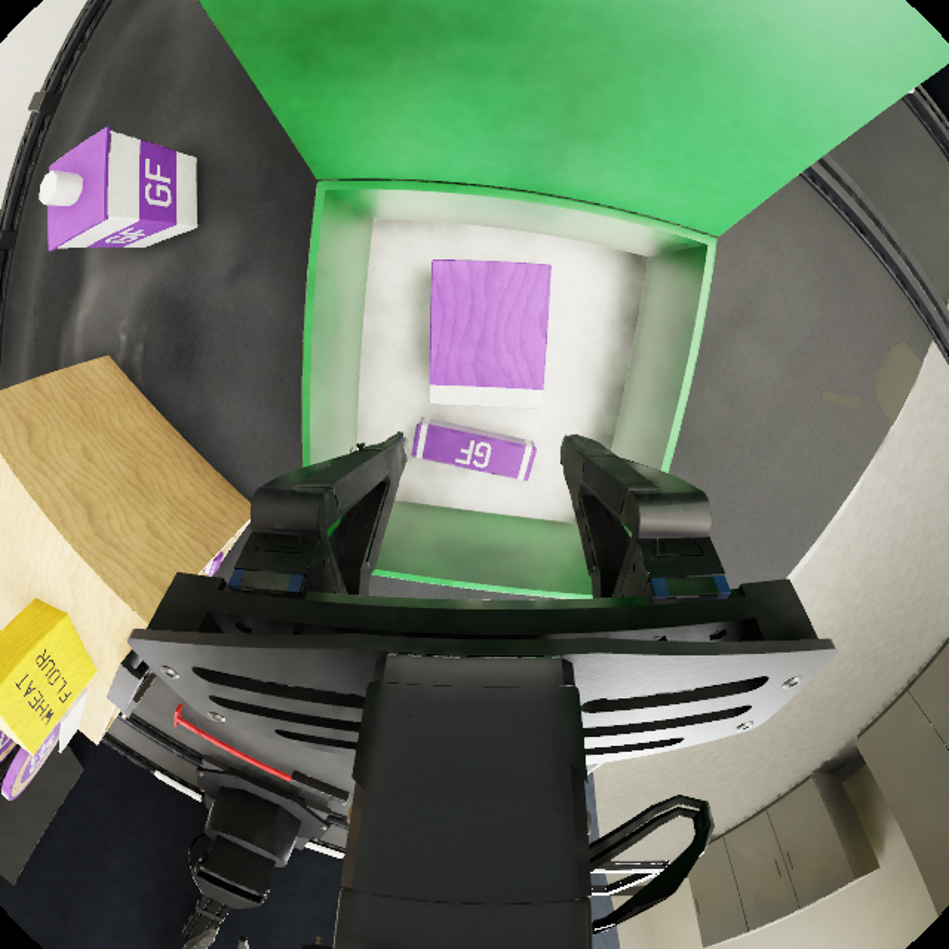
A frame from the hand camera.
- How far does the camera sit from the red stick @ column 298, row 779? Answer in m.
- about 0.417 m
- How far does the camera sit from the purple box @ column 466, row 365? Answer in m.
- about 0.193 m
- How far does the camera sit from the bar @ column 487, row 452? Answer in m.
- about 0.229 m
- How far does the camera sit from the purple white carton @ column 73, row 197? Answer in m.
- about 0.121 m
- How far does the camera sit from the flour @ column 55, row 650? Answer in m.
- about 0.156 m
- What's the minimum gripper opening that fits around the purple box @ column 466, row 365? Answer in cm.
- about 5.2 cm
